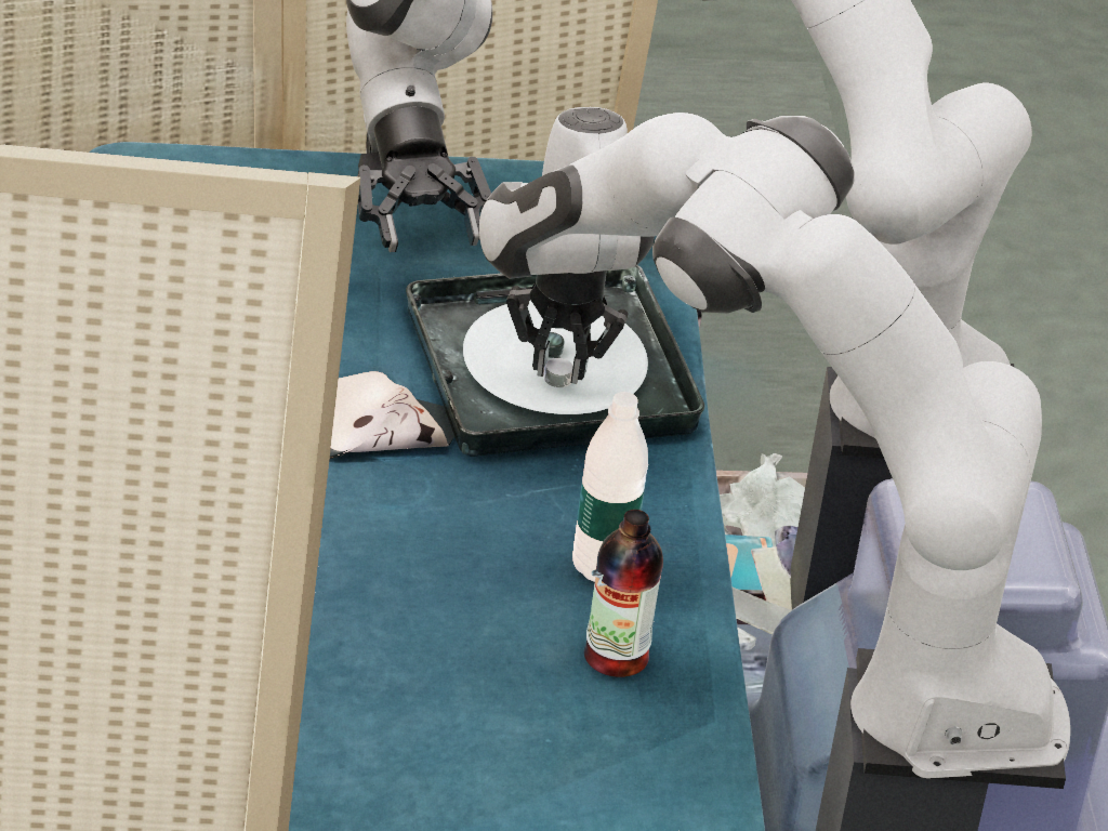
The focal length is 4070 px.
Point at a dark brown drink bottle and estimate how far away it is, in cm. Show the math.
Position in the image: (632, 550)
Edge pixels: (594, 588), (656, 597)
Apparent size = √((656 - 594)² + (597 - 588)²) = 63 px
True size ≈ 6.4 cm
Distance = focal length · true size / apparent size = 4070 · 6.4 / 63 = 413.5 cm
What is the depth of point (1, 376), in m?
3.219
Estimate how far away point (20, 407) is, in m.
3.239
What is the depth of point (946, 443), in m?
3.849
